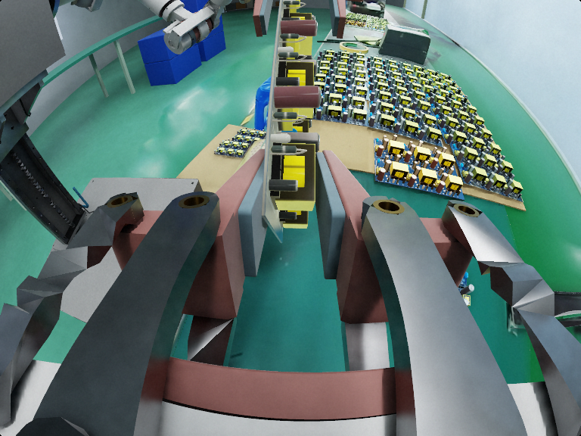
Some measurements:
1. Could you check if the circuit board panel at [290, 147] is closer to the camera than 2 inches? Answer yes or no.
no
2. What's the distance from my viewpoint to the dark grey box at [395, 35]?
approximately 22.9 inches
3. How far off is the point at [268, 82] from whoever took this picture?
approximately 43.9 inches
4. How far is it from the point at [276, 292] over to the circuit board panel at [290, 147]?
approximately 7.0 inches
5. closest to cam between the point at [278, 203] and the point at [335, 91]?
the point at [278, 203]
